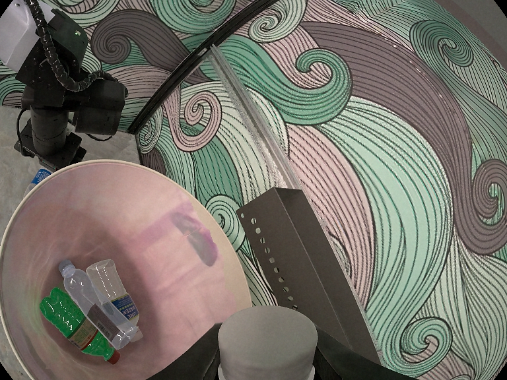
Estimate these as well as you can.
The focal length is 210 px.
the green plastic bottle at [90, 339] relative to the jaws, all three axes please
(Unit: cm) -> 25.4 left; 18.7 down; 10.9 forward
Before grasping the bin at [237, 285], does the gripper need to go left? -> Yes.
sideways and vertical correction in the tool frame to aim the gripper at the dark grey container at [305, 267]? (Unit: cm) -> 5.4 right; 4.6 down
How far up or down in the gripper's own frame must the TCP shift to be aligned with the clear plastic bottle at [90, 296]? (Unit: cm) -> 12.7 down
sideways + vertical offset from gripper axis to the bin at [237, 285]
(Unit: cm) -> 2.5 left; 8.7 down
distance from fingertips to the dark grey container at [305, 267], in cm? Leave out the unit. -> 16.2
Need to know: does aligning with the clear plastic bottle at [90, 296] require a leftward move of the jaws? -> Yes.
